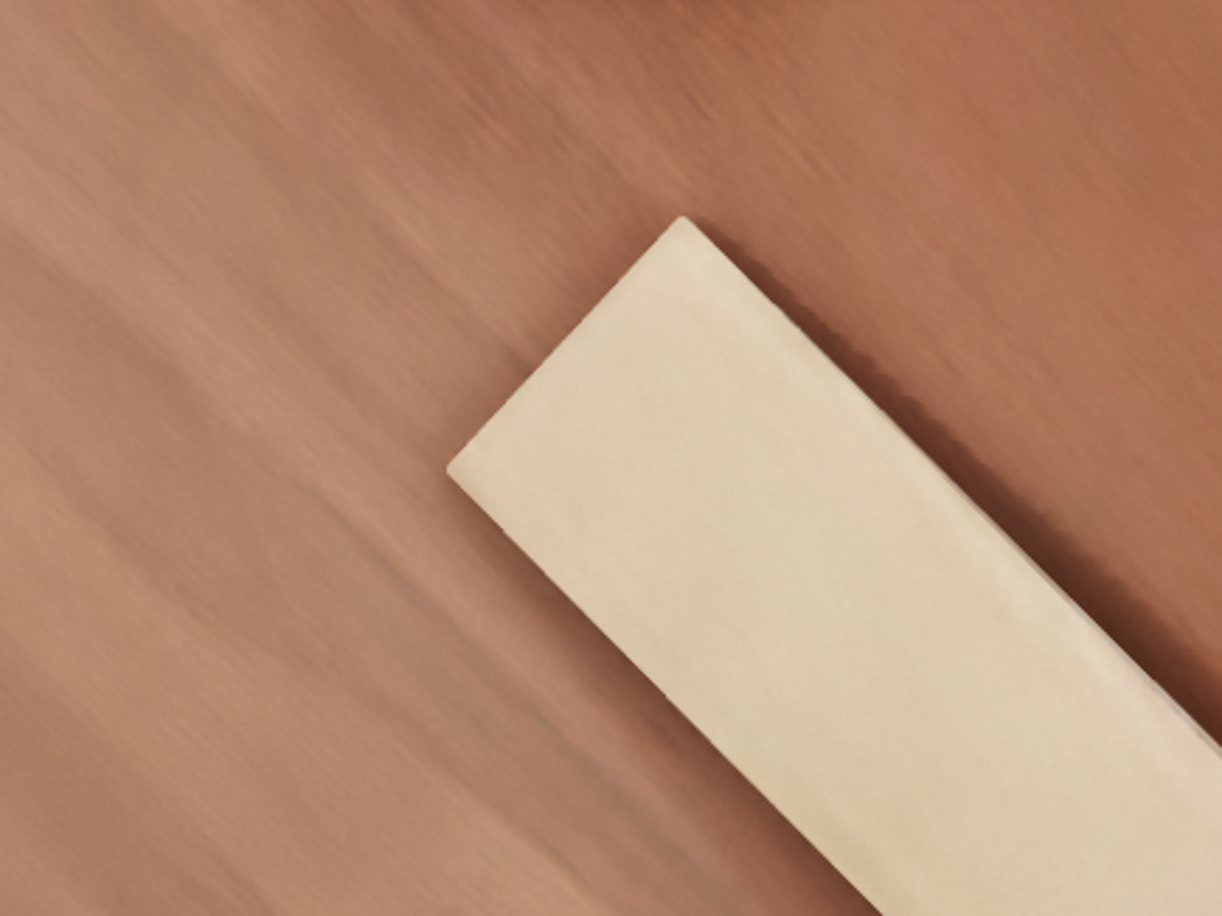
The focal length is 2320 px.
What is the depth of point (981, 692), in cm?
18.9
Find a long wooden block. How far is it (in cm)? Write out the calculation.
Location: (936, 698)
Edges: (826, 859), (1081, 608)
Apparent size = sqrt((1081 - 826)^2 + (859 - 608)^2) = 358 px
Actual size ≈ 2.9 cm
Distance = focal length * actual size / apparent size = 2320 * 2.9 / 358 = 18.8 cm
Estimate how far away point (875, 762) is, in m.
0.191
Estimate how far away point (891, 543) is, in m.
0.189
